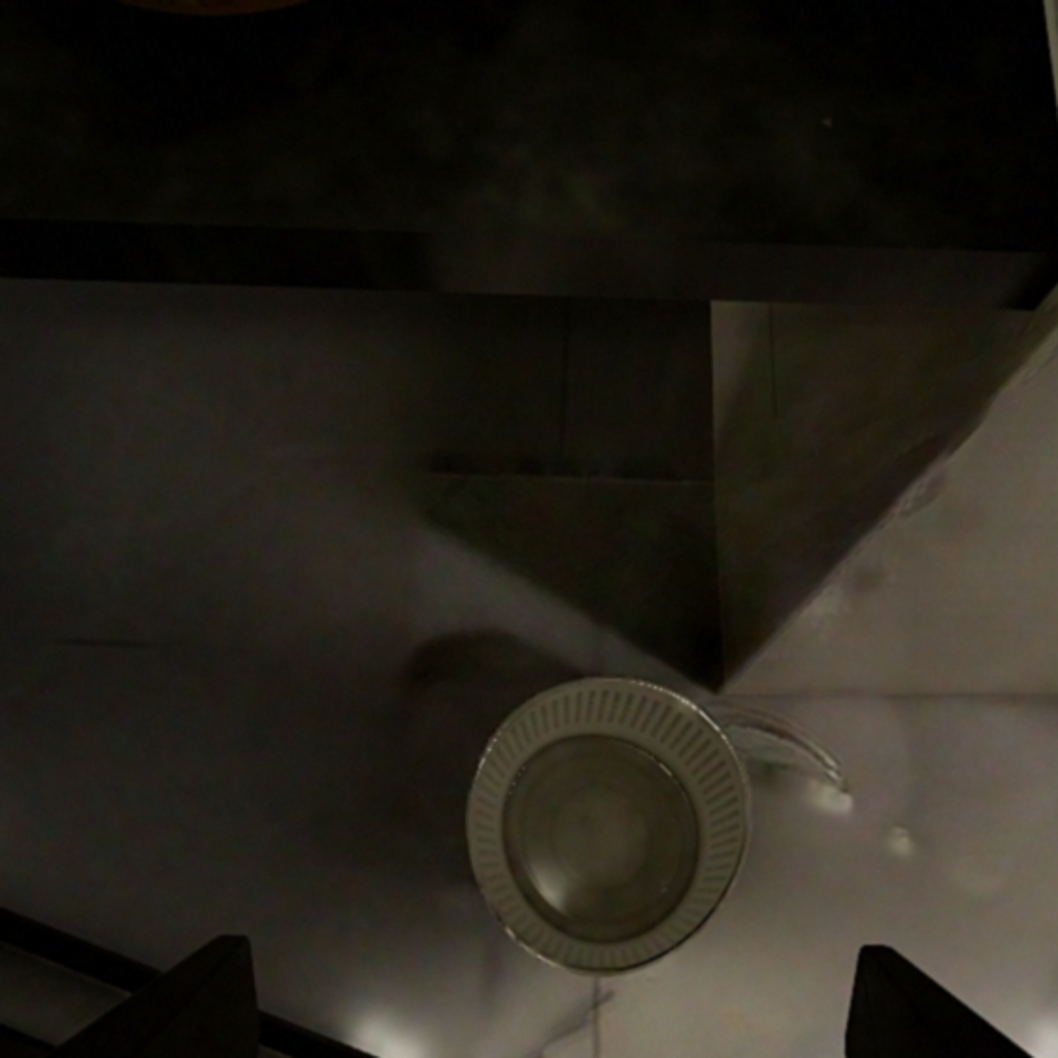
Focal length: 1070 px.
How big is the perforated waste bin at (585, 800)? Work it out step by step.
Real size ~ 21.8 cm
Opposite edges: (609, 675), (609, 976)
Apparent size = 976 - 675 = 301 px
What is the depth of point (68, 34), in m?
0.34
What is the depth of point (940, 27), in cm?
35.0
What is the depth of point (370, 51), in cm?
34.0
